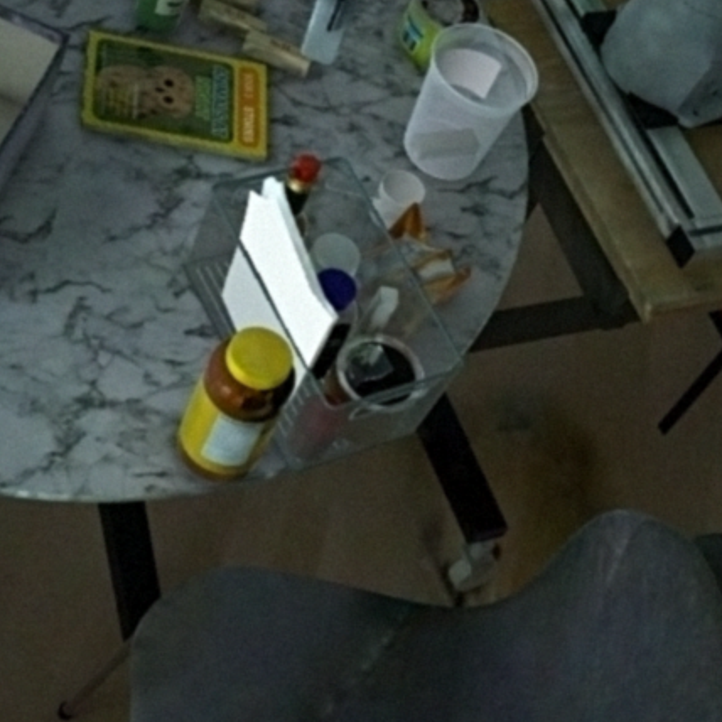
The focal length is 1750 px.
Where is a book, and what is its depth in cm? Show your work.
Pixel: (177, 86)
Edges: (84, 78), (266, 113)
Apparent size = √((266 - 84)² + (113 - 78)²) = 185 px
Real size ≈ 19.1 cm
Distance from the camera = focal length × real size / apparent size = 1750 × 19.1 / 185 = 180.7 cm
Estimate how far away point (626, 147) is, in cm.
200.2
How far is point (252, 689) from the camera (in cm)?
177.9
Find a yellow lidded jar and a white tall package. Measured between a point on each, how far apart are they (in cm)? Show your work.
Yellow lidded jar: pixel (215, 422), depth ≈ 149.8 cm
White tall package: pixel (267, 221), depth ≈ 150.9 cm
Gap in the image plane ≈ 17.9 cm
Depth gap = 150.9 - 149.8 = 1.1 cm
Total distance = √(gap in the image plane² + depth gap²) = √(17.9² + 1.1²) = 17.9 cm
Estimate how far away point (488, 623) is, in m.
1.875
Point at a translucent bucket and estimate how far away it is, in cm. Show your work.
Pixel: (481, 58)
Edges: (410, 158), (509, 36)
Apparent size = √((509 - 410)² + (158 - 36)²) = 157 px
Real size ≈ 16.4 cm
Distance from the camera = focal length × real size / apparent size = 1750 × 16.4 / 157 = 182.8 cm
